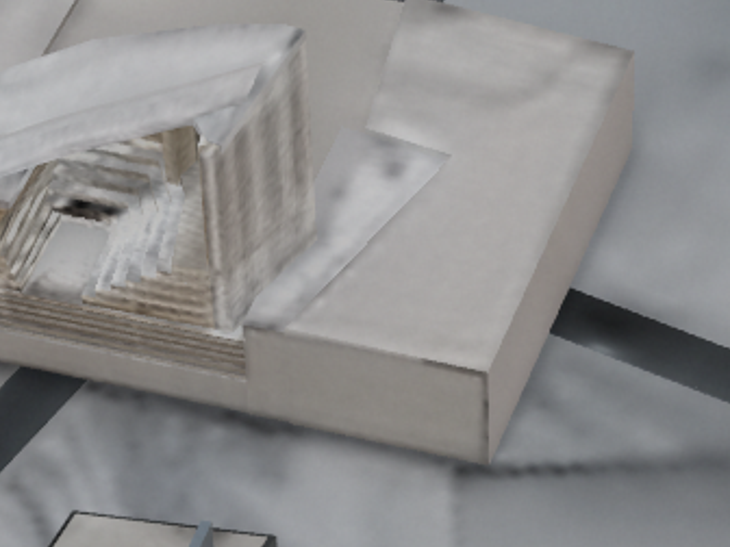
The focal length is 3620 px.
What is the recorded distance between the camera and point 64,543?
2082 mm

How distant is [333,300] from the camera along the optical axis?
237.5 centimetres

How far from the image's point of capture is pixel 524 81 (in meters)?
2.53

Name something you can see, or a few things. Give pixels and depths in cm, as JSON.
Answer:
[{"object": "white building model", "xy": [326, 211], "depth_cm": 244.8}]

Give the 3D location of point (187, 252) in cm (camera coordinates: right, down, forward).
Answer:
(-11.5, -1.3, 236.2)

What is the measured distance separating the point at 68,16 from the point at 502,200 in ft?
1.24

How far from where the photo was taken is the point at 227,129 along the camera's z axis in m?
2.28

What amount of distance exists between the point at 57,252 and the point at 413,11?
0.33m

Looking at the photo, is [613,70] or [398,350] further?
[613,70]

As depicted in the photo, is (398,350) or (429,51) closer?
(398,350)

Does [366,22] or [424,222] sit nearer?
[424,222]

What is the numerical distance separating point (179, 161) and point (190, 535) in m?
0.40

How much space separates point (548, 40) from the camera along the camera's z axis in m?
2.56

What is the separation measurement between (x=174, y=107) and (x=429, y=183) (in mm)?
226

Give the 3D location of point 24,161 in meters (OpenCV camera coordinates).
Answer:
(-0.221, -0.073, 2.355)

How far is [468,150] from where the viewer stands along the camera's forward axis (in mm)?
2480

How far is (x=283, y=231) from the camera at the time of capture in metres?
2.38

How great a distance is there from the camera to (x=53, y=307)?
241.6 cm
